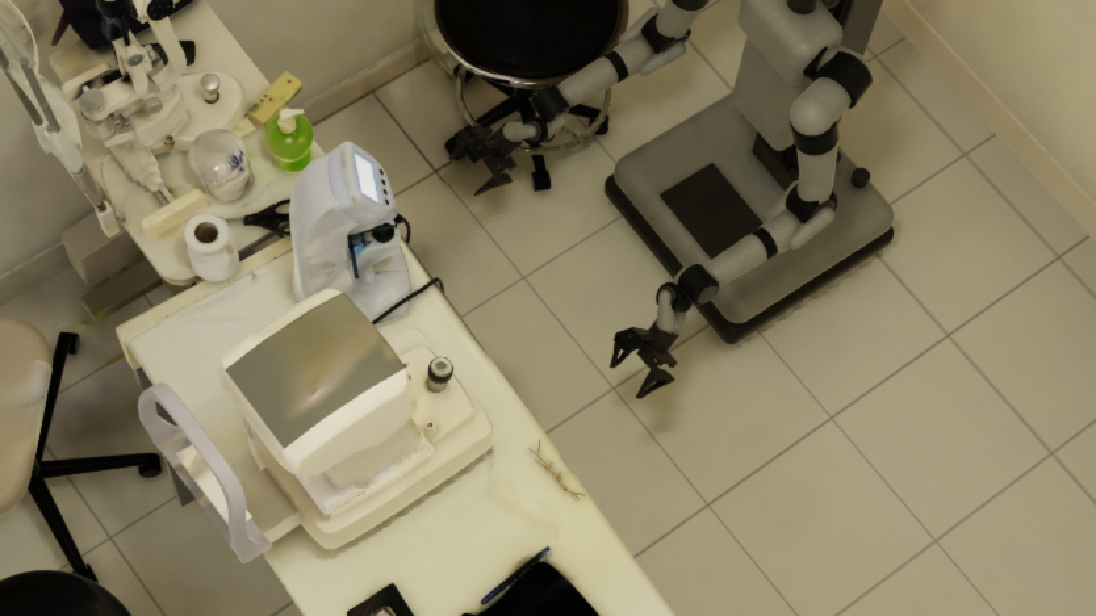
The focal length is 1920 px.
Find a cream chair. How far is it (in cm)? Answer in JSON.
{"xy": [37, 394], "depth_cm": 362.8}
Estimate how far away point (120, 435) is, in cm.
406.4
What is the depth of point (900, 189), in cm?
452.9
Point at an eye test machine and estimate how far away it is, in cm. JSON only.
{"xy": [389, 407], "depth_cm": 282.0}
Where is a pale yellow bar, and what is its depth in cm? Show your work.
Location: (188, 198)
Edges: (143, 230), (204, 194)
Apparent span = √((204 − 143)² + (230 − 194)²) = 71 px
Actual span ≈ 12.3 cm
Depth = focal length × actual span / apparent span = 1920 × 12.3 / 71 = 332.6 cm
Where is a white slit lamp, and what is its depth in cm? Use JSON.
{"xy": [139, 134], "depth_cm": 330.1}
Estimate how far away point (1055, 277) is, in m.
4.477
